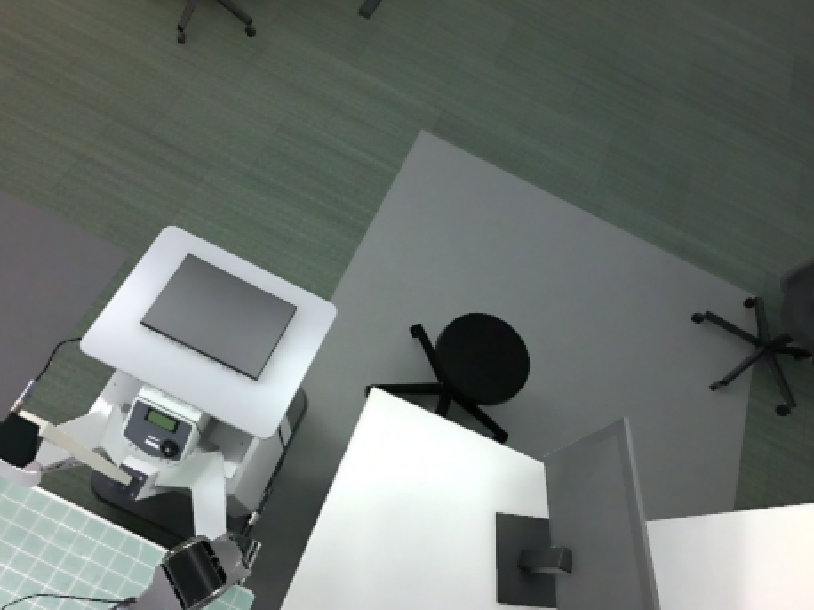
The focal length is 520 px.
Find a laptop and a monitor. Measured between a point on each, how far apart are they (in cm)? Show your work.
Laptop: at (233, 313), depth ~ 132.0 cm
Monitor: at (601, 594), depth ~ 104.3 cm
Offset across the image ~ 100.4 cm
Depth offset = 132.0 - 104.3 = 27.7 cm
Distance = sqrt(offset across the image**2 + depth offset**2) = sqrt(100.4**2 + 27.7**2) = 104.2 cm
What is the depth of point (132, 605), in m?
0.820
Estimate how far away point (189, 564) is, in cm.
76.3
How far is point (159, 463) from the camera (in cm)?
127.2
